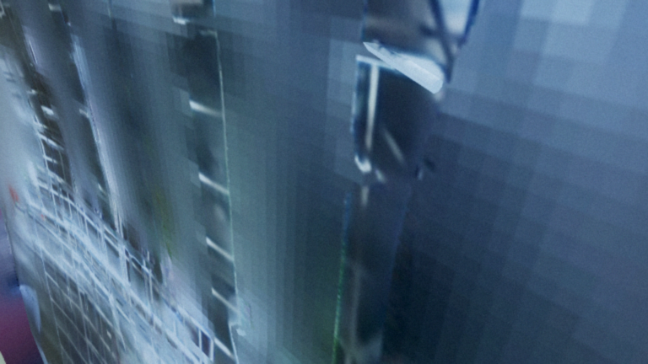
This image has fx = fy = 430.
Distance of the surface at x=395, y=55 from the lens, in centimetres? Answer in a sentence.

From the lens, the surface at x=395, y=55 is about 14.8 centimeters away.

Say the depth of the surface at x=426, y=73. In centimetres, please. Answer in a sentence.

The surface at x=426, y=73 is at a depth of 13.8 centimeters.

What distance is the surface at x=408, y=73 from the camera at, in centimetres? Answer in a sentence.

The camera is separated from the surface at x=408, y=73 by 14.3 centimeters.

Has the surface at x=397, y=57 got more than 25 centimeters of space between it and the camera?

No

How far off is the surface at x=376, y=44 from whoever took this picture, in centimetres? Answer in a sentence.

In camera coordinates, the surface at x=376, y=44 has a depth of 15.4 centimeters.

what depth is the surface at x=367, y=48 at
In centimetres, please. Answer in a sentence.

In this image, the depth of the surface at x=367, y=48 is roughly 15.7 centimeters.

